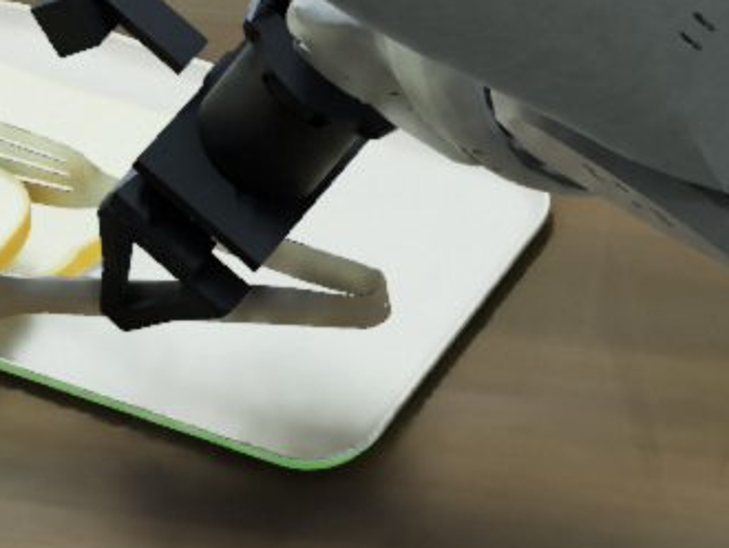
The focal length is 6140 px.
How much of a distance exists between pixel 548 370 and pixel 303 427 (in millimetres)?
112

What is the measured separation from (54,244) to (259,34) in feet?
0.894

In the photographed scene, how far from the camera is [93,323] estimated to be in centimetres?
262.3

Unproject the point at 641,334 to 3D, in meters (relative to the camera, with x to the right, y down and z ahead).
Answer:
(0.118, 0.026, 2.624)

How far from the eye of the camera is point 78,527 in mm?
2527

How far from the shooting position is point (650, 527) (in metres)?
2.530

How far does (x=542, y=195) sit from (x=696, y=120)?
829 millimetres

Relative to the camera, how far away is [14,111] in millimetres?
2713

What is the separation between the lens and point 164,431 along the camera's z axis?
2573 millimetres

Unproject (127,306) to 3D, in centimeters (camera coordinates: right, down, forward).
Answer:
(-9.7, 1.3, 249.7)

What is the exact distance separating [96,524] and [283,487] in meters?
0.081

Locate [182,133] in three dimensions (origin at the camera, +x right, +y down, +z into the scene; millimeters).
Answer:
(-72, -56, 2441)

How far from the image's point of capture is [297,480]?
8.367ft

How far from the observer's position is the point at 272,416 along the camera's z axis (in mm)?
2577

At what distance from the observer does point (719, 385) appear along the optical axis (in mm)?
2599

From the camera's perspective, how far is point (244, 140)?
2422 mm

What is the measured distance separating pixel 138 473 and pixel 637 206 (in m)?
0.617
